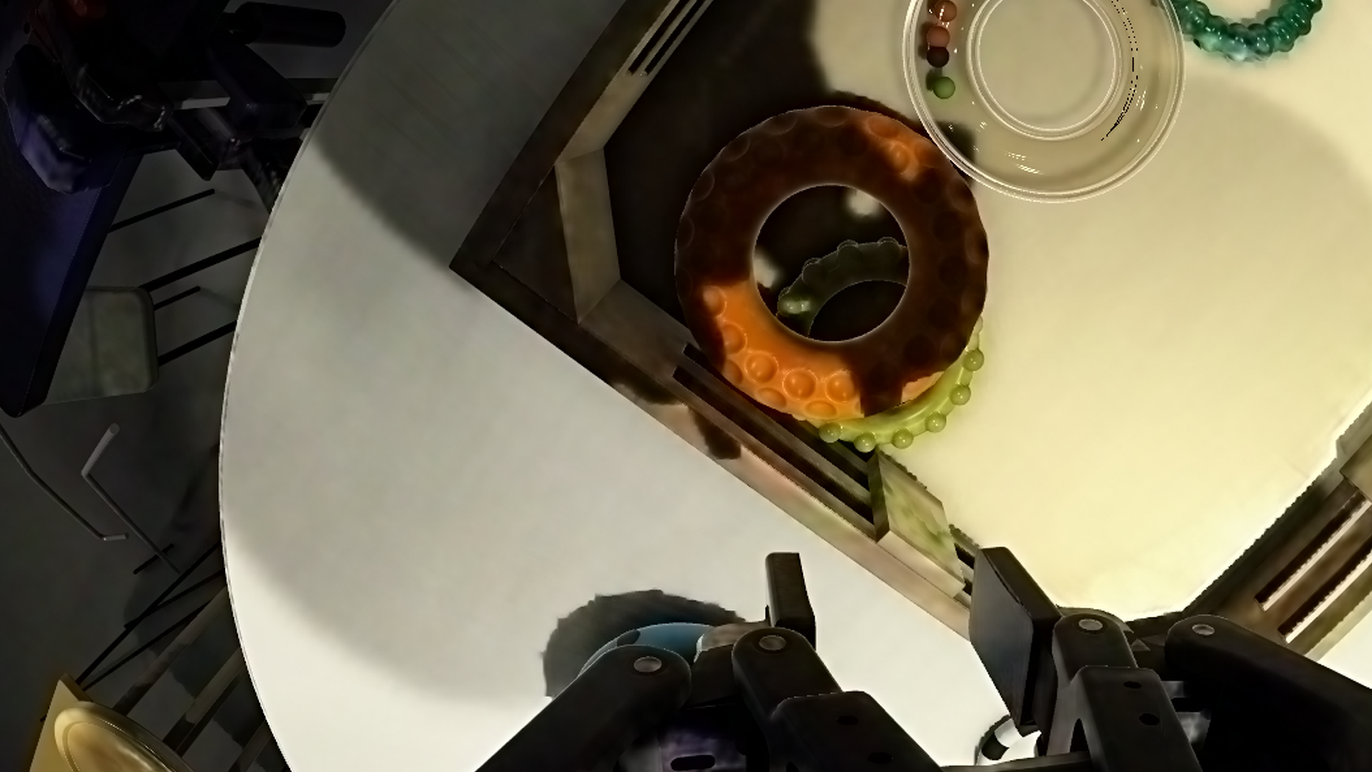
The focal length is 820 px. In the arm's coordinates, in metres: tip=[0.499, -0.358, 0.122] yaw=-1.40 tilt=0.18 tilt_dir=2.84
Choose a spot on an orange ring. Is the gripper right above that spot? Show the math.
Orange ring: at (776, 375)
Where the gripper would land: (862, 397)
Error right in the picture ≈ -0.026 m
Error up in the picture ≈ 0.020 m
Picture right, in the arm's axes = (cos(yaw), sin(yaw)) = (cos(-1.40), sin(-1.40)) = (0.170, -0.985)
Picture up, in the arm's axes = (-sin(yaw), cos(yaw)) = (0.985, 0.170)
Move = error right × picture right + error up × picture up = -0.026 × (0.170, -0.985) + 0.020 × (0.985, 0.170) = (0.015, 0.029) m
Target = tip + move = (0.499, -0.358) + (0.015, 0.029) = (0.514, -0.329) m
Distance to move = √(0.015² + 0.029²) = 0.033 m
Lined up (within 0.02 m)? 0.033 ≥ 0.02, so no
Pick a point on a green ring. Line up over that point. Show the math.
Green ring: at (1193, 18)
Where the gripper would land: (862, 397)
Error right in the picture ≈ 0.097 m
Error up in the picture ≈ 0.126 m
Picture right, in the arm's axes = (cos(yaw), sin(yaw)) = (cos(-1.40), sin(-1.40)) = (0.170, -0.985)
Picture up, in the arm's axes = (-sin(yaw), cos(yaw)) = (0.985, 0.170)
Move = error right × picture right + error up × picture up = 0.097 × (0.170, -0.985) + 0.126 × (0.985, 0.170) = (0.141, -0.074) m
Target = tip + move = (0.499, -0.358) + (0.141, -0.074) = (0.640, -0.432) m
Distance to move = √(0.141² + (-0.074)²) = 0.159 m
Lined up already (within 0.02 m)? 0.159 ≥ 0.02, so no
